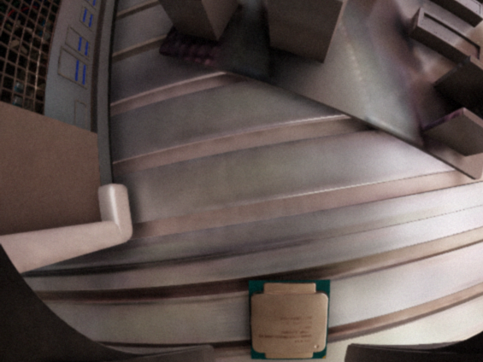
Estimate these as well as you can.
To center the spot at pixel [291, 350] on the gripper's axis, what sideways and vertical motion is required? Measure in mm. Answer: 8mm right and 30mm down
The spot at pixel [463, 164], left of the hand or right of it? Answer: right
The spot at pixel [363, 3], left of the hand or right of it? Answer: right
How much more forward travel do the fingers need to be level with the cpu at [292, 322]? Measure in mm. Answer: 36mm
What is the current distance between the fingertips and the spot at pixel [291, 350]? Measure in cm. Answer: 4.4cm
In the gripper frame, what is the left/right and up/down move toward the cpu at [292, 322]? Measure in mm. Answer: 8mm right and 12mm down
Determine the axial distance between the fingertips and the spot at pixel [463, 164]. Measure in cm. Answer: 5.8cm
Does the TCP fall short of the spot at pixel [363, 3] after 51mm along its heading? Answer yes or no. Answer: yes
